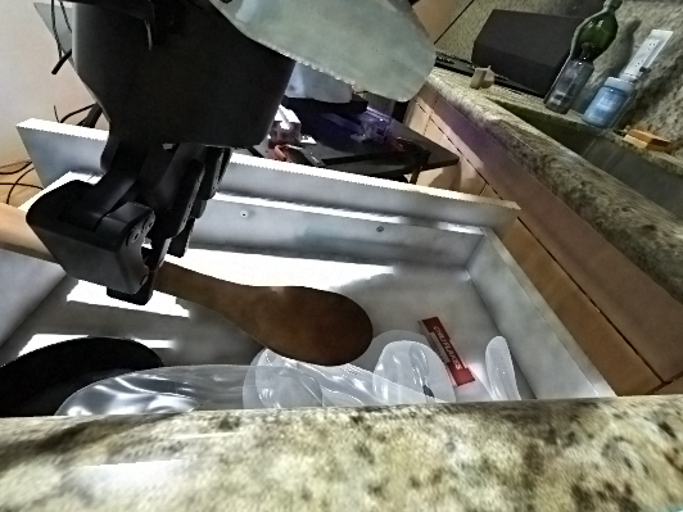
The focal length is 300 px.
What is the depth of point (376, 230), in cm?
31.7
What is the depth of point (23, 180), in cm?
128.7
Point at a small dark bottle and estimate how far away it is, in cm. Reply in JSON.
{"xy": [583, 63], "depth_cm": 79.3}
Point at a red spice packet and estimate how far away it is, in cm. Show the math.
Position in the image: (458, 370)
Endpoints: (428, 318), (464, 384)
Size in the image = √((464 - 428)² + (384 - 318)²) = 75 px
Actual size ≈ 6.5 cm
Distance from the camera = focal length · actual size / size in the image = 300 · 6.5 / 75 = 26.0 cm
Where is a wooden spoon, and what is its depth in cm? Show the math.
Position in the image: (289, 329)
Endpoints: (167, 294), (372, 338)
Size in the image = √((372 - 167)² + (338 - 294)²) = 210 px
Actual size ≈ 14.9 cm
Distance from the camera = focal length · actual size / size in the image = 300 · 14.9 / 210 = 21.3 cm
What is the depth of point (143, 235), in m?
0.122
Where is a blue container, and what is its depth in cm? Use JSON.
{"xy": [609, 102], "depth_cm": 81.2}
